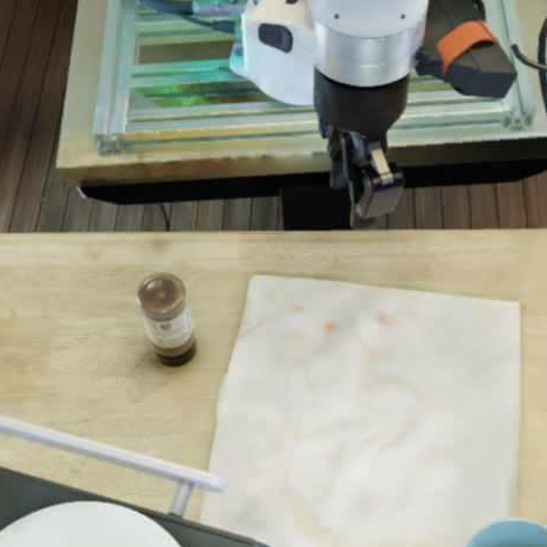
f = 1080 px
[request] How long would a straight line from the spice bottle at pixel (178, 327) to the spot at pixel (307, 39) be?
[reply] Around 0.32 m.
[request] how far away is the spice bottle at pixel (178, 327) from the camera in this shot
[reply] I'd say 0.99 m.
[request] Measured from the camera, is the spot at pixel (69, 361) farther than the spot at pixel (546, 204)? Answer yes or no.
[reply] no
[request] Any idea how far the spot at pixel (43, 287) is from the spot at pixel (217, 187)?
[reply] It's about 0.31 m.
